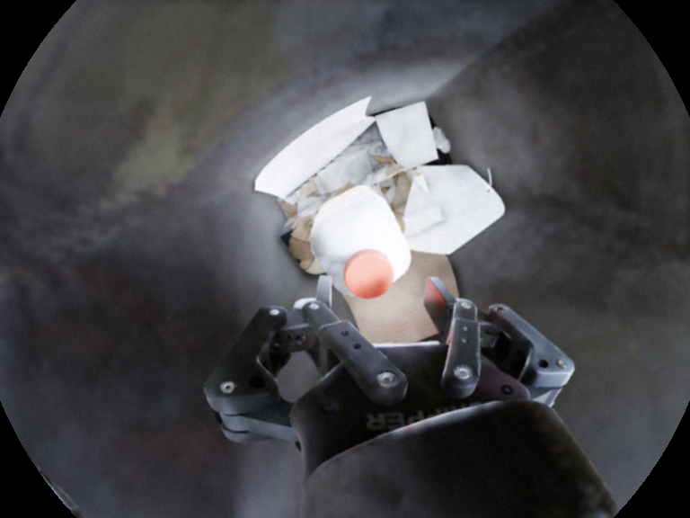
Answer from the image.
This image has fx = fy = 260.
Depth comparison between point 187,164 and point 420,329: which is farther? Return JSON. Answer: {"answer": "point 420,329"}
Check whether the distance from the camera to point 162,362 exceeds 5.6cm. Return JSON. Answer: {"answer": true}
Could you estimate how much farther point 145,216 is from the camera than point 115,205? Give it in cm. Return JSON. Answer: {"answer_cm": 3.2}
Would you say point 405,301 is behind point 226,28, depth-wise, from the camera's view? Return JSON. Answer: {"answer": true}
